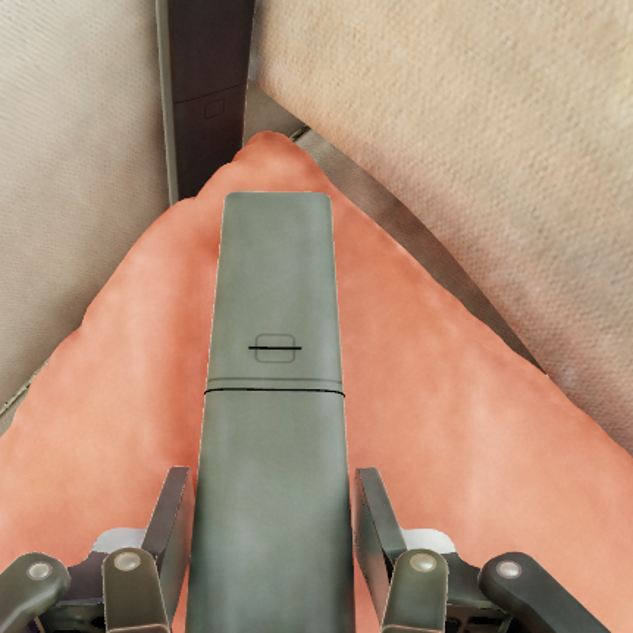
how far is it the black remote near [221, 34] to the remote control near [253, 614]
No need to be exact.
Approx. 23 cm

From the camera's point of view, is the black remote near [221, 34] or the remote control near [253, 614] farther away?
The black remote

How much more remote from the camera is the spot at [595, 410] than the spot at [326, 234]? No need to be exact.
Approx. 3 cm

Check whether the spot at [269, 160] lies at a greater depth than the spot at [585, 194].
Yes

Between the spot at [397, 63] and the spot at [91, 599], which is further from where the shot was taken?
The spot at [397, 63]

Checking: how far is the spot at [297, 319] from my camera right now? No need to be exact.
Approx. 15 cm

